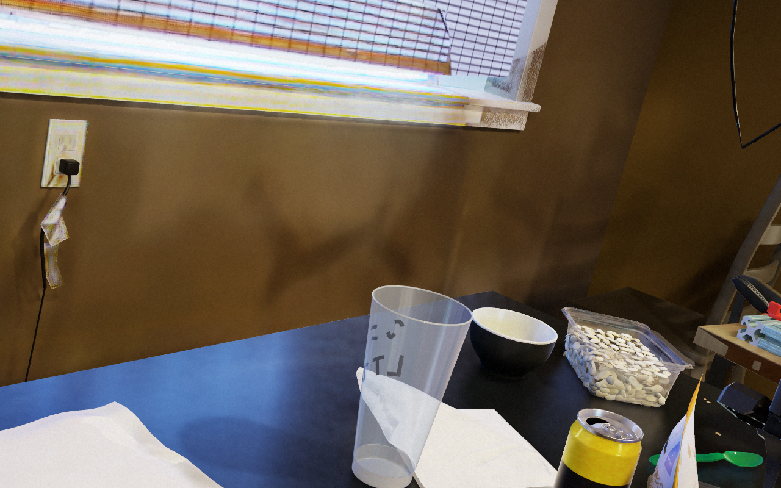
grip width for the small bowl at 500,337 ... 10.3 cm.
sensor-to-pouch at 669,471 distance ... 65.9 cm.
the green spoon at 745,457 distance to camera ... 108.7 cm.
